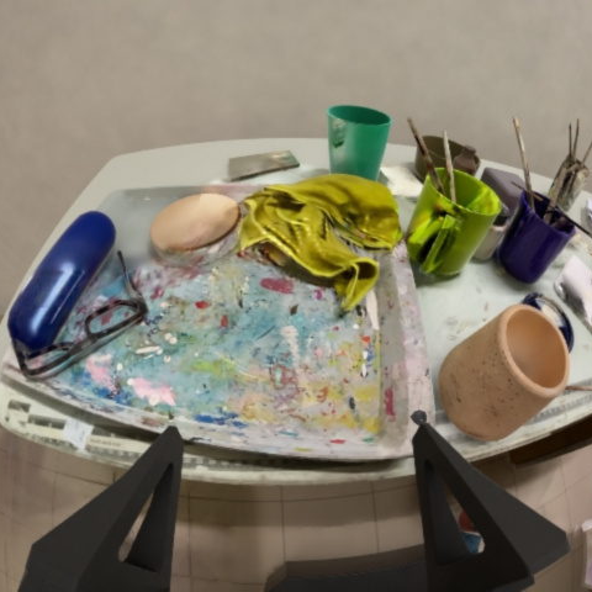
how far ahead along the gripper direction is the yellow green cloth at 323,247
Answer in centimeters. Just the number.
19.8
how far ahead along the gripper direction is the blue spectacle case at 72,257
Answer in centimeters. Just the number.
16.3
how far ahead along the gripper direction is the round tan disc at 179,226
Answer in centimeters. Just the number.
24.1
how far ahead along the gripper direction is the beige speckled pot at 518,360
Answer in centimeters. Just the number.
8.7
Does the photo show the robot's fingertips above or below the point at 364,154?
below
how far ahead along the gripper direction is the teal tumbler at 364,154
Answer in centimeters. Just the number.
31.9
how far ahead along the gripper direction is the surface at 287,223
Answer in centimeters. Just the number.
24.0
